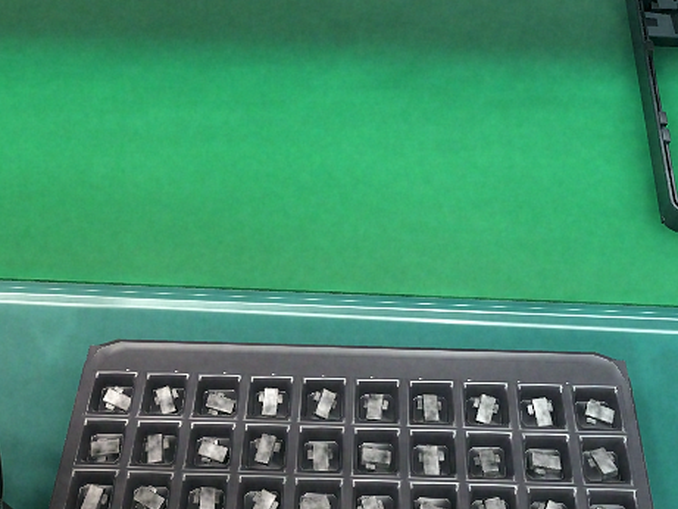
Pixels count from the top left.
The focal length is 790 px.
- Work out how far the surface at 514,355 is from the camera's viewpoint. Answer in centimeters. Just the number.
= 22.0
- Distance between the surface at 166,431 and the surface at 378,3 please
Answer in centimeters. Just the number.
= 24.6
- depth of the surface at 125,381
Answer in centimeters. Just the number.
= 22.1
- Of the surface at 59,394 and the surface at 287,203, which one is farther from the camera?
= surface at 287,203
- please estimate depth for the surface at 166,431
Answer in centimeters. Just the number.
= 21.3
